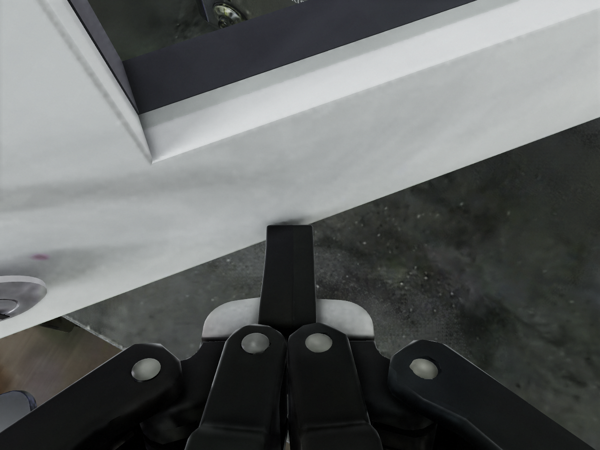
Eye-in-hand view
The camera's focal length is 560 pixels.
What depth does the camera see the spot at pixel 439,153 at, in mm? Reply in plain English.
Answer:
The spot at pixel 439,153 appears at a camera distance of 138 millimeters.
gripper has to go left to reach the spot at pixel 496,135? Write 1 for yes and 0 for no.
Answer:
0
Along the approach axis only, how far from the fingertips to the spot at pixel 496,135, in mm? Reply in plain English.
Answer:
Counting only the direction the gripper points, the spot at pixel 496,135 is ahead of the jaw tips by 11 millimeters.
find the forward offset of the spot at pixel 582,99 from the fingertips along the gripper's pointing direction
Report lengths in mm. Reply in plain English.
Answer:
Looking down the gripper's axis, the fingertips are behind the spot at pixel 582,99 by 15 millimeters.
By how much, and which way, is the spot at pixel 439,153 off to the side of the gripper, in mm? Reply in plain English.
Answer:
In the left-right direction, the spot at pixel 439,153 is displaced from the claw by 37 millimeters right.
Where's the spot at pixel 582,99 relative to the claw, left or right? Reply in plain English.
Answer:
In this image, the spot at pixel 582,99 sits on the gripper's right.
